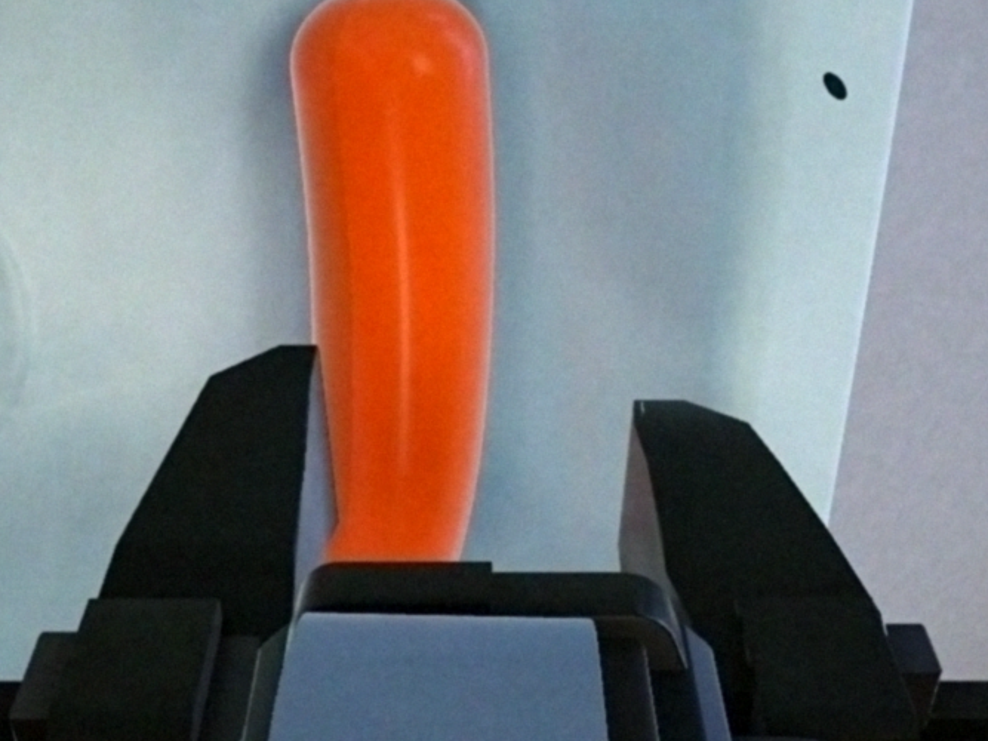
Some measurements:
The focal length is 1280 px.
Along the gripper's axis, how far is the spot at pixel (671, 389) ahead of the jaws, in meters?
~0.024 m
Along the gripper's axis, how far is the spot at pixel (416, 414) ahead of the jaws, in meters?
~0.026 m
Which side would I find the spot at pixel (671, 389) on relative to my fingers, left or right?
right
